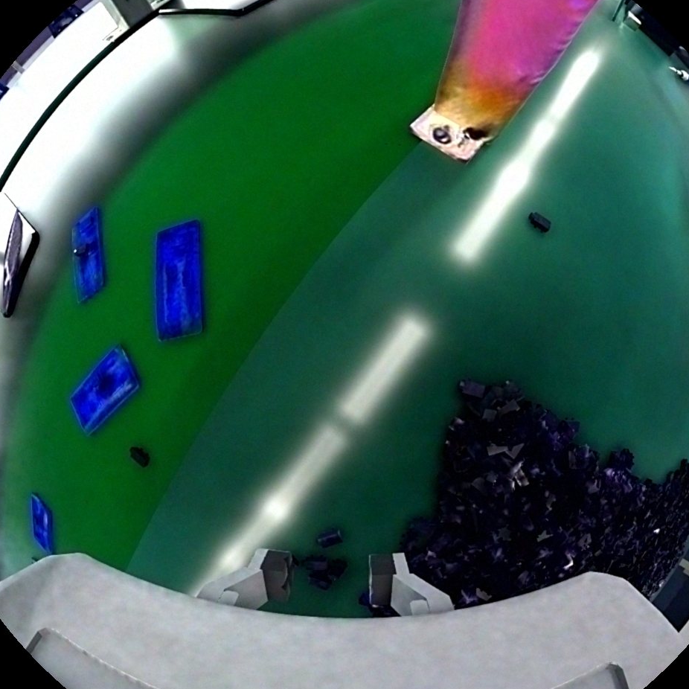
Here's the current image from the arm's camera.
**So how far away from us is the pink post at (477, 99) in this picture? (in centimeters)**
11.4 cm.

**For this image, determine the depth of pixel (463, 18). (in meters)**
0.071 m.

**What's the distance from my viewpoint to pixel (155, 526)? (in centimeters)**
13.9 cm.

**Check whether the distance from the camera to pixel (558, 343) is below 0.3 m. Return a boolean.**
True

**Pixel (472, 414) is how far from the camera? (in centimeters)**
13.7 cm.

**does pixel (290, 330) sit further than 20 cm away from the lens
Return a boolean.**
False

